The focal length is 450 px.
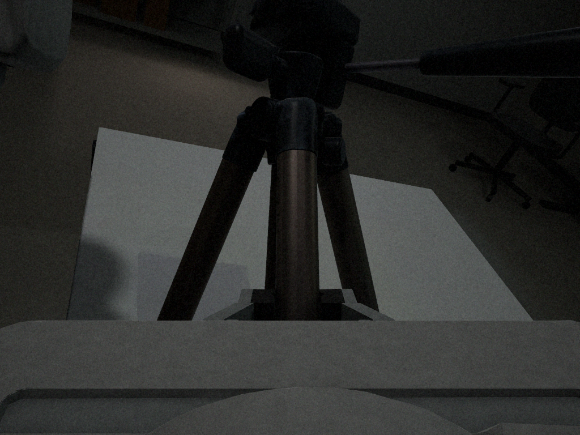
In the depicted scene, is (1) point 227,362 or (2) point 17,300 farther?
(2) point 17,300

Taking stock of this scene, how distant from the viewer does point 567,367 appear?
120mm

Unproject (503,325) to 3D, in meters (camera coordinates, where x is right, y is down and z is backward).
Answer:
(0.067, 0.034, -0.141)

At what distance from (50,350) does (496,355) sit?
126 mm

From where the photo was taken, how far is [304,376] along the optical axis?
116 mm

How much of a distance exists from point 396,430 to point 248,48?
187mm

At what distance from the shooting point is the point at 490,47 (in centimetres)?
20.8

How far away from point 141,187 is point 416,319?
49.2 cm

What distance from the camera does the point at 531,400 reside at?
0.11 meters

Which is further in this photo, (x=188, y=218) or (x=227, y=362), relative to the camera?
(x=188, y=218)

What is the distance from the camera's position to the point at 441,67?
0.22 m

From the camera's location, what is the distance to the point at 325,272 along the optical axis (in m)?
0.73

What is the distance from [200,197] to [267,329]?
0.65 meters

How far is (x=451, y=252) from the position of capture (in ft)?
3.02

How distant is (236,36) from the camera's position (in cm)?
20.6

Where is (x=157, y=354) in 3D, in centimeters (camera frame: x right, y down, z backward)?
(-3.7, 3.9, -12.6)
